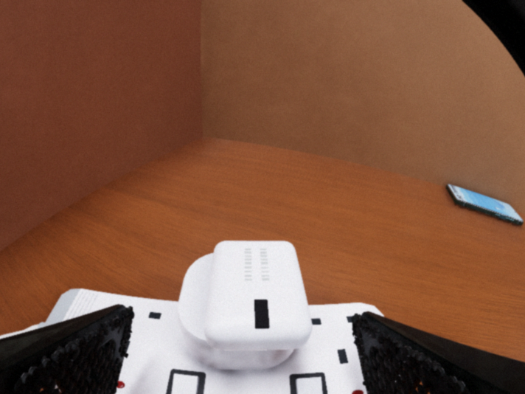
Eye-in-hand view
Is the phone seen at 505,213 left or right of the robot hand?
Right.

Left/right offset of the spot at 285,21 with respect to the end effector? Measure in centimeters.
Right: 6.7 cm.

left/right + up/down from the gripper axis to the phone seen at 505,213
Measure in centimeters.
Right: 40.3 cm and down: 1.4 cm.

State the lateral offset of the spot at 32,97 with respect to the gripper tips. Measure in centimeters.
Left: 23.2 cm.

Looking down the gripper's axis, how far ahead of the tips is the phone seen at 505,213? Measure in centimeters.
About 16.7 cm.

